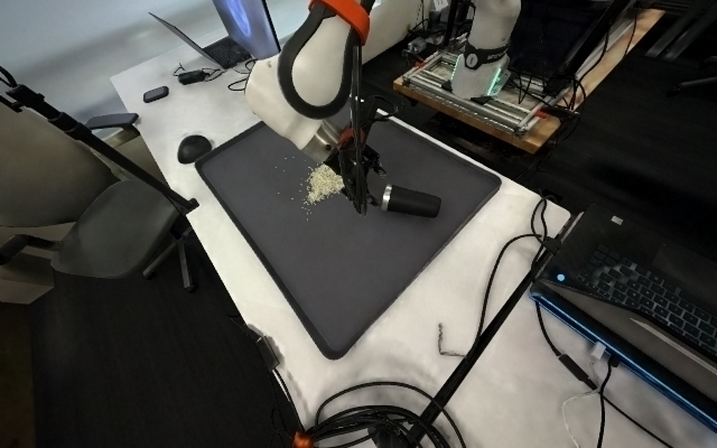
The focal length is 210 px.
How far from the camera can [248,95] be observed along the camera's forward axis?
1.131 feet

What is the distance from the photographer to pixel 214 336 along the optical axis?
46.64 inches

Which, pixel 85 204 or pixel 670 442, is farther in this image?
pixel 85 204

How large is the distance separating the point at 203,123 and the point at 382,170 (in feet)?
2.810

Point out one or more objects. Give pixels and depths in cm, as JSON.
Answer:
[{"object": "black computer mouse", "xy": [189, 148], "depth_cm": 75.0}, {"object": "black tumbler", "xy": [415, 199], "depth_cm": 51.7}, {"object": "black cable", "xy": [316, 429], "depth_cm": 37.0}, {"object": "open laptop", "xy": [212, 50], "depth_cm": 119.5}, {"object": "black laptop", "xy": [613, 270], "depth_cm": 42.1}]

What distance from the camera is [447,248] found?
20.47 inches

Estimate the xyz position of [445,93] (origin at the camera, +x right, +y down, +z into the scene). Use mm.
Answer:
(319, -480, 768)

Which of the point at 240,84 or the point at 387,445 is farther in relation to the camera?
the point at 240,84

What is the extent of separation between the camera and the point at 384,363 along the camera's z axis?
422 mm

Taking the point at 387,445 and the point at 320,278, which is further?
the point at 320,278

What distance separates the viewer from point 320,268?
52.7 cm

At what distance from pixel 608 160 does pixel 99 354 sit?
3449mm

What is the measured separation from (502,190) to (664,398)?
1.503ft

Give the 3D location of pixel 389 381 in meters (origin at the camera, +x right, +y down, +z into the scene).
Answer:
(0.060, 0.307, 0.408)

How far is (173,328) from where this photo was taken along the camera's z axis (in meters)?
1.230

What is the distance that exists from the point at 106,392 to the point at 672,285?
2.208 meters

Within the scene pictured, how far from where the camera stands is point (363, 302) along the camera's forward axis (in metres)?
0.477

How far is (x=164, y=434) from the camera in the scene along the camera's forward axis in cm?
100.2
